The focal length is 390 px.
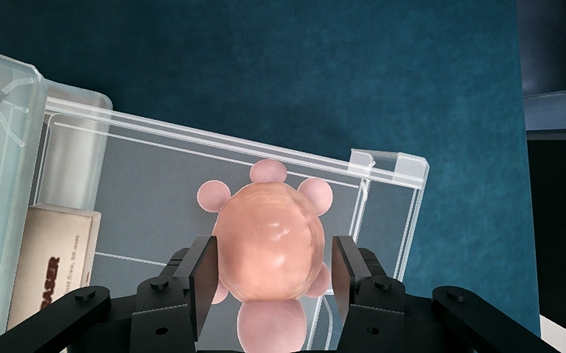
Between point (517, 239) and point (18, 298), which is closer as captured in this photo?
point (18, 298)

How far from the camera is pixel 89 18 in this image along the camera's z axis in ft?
0.565

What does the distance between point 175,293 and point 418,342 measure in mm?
66

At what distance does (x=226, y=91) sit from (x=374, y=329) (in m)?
0.131

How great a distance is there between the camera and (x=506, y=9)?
19.4 centimetres

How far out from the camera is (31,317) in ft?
0.311

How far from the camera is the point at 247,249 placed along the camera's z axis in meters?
0.150

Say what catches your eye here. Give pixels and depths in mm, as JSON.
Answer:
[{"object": "turtle toy", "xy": [270, 279], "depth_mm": 152}]

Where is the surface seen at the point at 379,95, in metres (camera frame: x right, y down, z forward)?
(0.047, -0.039, 0.191)

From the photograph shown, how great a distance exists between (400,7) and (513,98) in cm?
7.4

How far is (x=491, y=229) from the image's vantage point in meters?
0.204

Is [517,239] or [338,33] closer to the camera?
[338,33]

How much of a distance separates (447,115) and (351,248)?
0.098 meters

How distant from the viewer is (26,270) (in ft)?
0.516

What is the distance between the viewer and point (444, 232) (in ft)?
0.659

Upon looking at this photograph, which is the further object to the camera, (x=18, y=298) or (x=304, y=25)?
(x=304, y=25)

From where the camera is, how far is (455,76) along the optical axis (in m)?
0.194

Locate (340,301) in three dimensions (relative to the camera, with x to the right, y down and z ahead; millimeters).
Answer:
(20, 43, 134)
